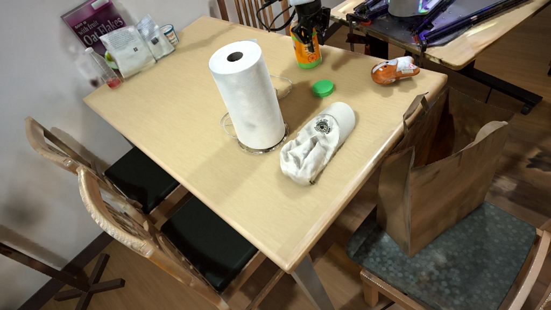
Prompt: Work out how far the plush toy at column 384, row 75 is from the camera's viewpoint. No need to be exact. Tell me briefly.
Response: 98cm or so.

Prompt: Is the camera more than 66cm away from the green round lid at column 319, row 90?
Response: yes

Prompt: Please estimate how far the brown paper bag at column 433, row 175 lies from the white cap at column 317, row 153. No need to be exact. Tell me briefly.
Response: The distance is about 28cm.

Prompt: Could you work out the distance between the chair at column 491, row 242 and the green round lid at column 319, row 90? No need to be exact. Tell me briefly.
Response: That's roughly 68cm.

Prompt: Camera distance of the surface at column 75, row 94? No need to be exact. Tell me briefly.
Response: I'd say 145cm.

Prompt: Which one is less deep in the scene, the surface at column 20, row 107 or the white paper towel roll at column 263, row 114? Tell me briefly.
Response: It's the white paper towel roll at column 263, row 114.

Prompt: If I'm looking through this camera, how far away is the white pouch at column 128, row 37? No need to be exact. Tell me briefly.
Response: Somewhere near 140cm.

